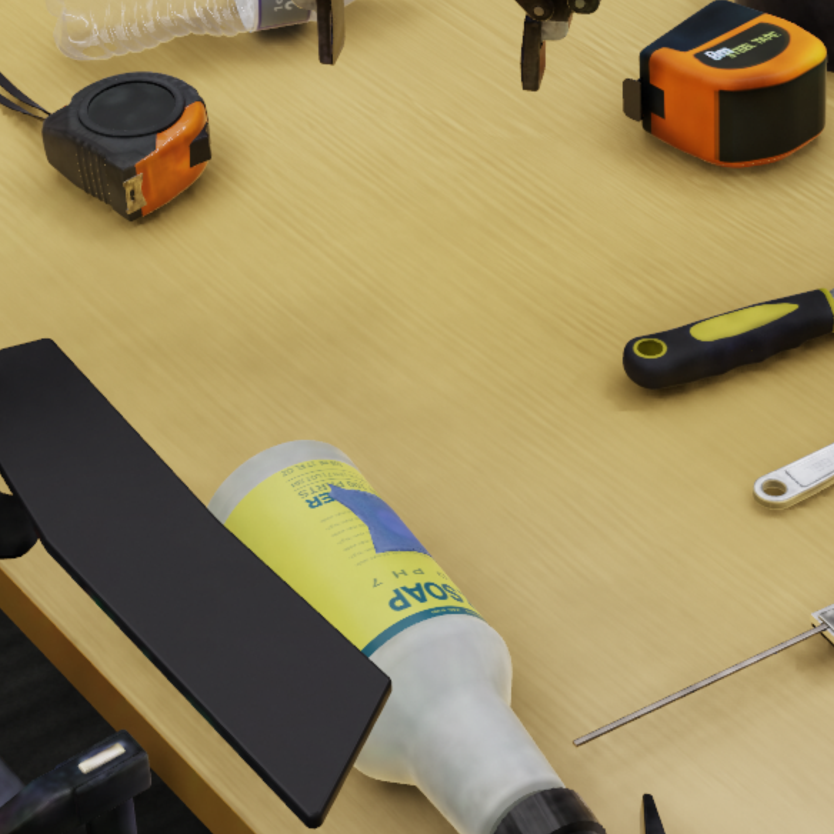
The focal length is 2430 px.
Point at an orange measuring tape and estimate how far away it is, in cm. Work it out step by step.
Position in the image: (706, 64)
Edge pixels: (646, 47), (825, 125)
Size in pixels = √((825 − 646)² + (125 − 47)²) = 195 px
Actual size ≈ 9.9 cm
Distance = focal length × actual size ÷ size in pixels = 2430 × 9.9 ÷ 195 = 123.4 cm
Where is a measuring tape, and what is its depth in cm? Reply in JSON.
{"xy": [139, 173], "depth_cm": 114.9}
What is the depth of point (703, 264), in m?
1.143
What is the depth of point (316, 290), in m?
1.123
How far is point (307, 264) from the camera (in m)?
1.139
